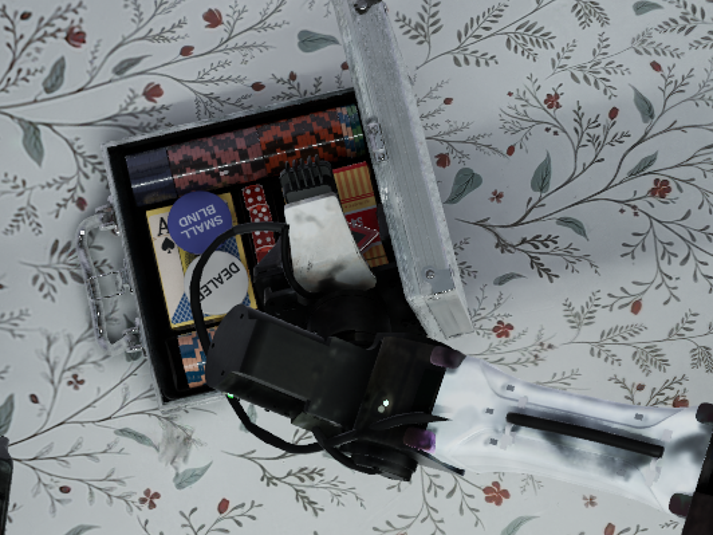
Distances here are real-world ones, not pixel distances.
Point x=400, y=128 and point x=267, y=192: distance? ~0.8 feet
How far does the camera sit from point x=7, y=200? ~4.5 feet
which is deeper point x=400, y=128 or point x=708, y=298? point x=708, y=298
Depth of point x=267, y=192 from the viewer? ~4.4 feet
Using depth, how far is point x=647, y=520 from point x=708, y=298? ~0.6 feet
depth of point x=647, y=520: ~4.4 feet
